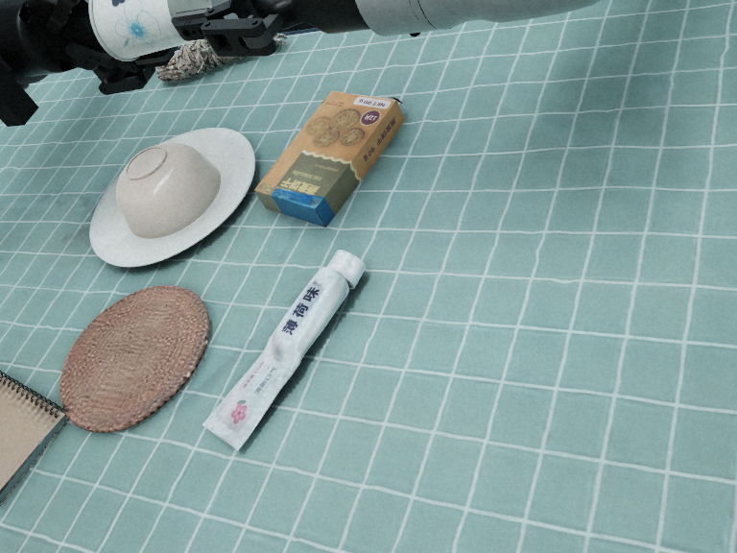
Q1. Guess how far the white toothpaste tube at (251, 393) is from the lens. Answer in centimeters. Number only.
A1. 60.3

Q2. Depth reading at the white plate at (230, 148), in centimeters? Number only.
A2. 84.3

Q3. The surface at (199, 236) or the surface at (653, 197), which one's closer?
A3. surface at (653, 197)

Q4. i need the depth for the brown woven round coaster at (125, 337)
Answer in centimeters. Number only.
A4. 71.0

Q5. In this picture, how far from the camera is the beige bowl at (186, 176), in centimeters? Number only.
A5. 78.2

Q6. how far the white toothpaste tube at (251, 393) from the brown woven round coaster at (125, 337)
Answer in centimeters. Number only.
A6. 17.7

